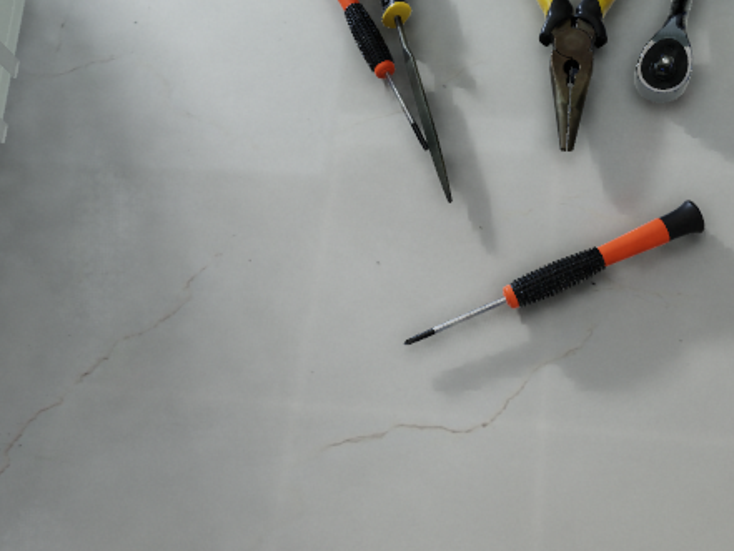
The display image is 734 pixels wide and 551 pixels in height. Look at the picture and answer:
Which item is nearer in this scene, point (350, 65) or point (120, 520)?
point (120, 520)

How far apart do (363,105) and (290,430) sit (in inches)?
6.75

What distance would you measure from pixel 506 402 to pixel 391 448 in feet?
0.177

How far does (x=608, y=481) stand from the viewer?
33.9 cm

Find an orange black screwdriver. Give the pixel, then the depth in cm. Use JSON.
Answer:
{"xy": [600, 260], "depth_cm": 36.4}

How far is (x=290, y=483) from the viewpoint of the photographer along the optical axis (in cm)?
36.3

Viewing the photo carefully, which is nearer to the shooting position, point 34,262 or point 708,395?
point 708,395

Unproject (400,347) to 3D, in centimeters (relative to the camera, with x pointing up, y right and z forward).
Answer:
(-3.3, 1.6, 37.7)

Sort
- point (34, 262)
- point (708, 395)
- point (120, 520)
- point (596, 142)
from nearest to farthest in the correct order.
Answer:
point (708, 395) < point (120, 520) < point (596, 142) < point (34, 262)

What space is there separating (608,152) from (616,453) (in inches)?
5.75

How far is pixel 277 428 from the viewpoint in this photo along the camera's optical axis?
0.373 m

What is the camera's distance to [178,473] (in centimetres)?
37.3

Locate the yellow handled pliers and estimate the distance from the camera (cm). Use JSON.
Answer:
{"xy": [560, 12], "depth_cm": 41.4}

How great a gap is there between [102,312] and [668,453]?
0.270m

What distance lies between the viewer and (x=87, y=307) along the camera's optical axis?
16.26 inches

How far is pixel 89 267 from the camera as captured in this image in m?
0.421

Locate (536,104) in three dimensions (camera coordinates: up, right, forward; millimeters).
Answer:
(87, 87, 413)

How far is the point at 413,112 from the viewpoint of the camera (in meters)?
0.423

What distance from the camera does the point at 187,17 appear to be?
0.473 meters
